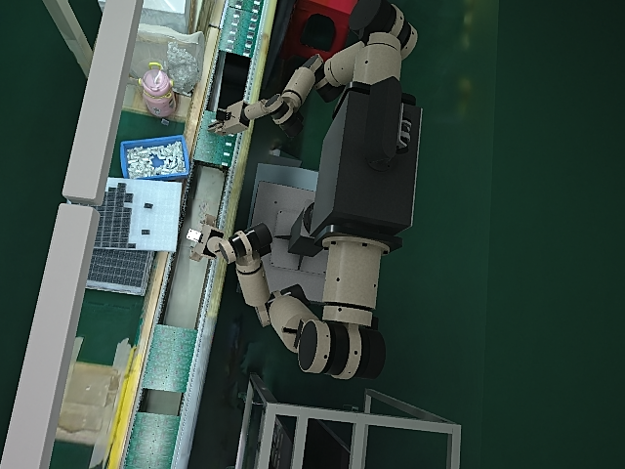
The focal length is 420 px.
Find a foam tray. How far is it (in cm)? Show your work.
Location: (117, 267)
Edges: (115, 290), (120, 250)
Span in pixels = √((120 − 115)² + (290 − 250)²) = 40 px
True span ≈ 11.6 cm
Depth = focal length × true span / span in pixels = 420 × 11.6 / 40 = 121.8 cm
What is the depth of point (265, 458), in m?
1.047
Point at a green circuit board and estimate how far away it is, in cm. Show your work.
Location: (160, 362)
Edges: (163, 389), (176, 327)
Span in pixels = √((176 − 163)² + (389 − 327)²) = 63 px
True span ≈ 18.2 cm
Depth = focal length × true span / span in pixels = 420 × 18.2 / 63 = 121.3 cm
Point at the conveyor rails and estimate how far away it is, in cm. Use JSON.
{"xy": [127, 406], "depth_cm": 121.0}
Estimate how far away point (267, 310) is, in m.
1.146
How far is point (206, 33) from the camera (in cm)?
154.3
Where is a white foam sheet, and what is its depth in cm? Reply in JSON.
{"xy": [155, 191], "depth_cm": 127.6}
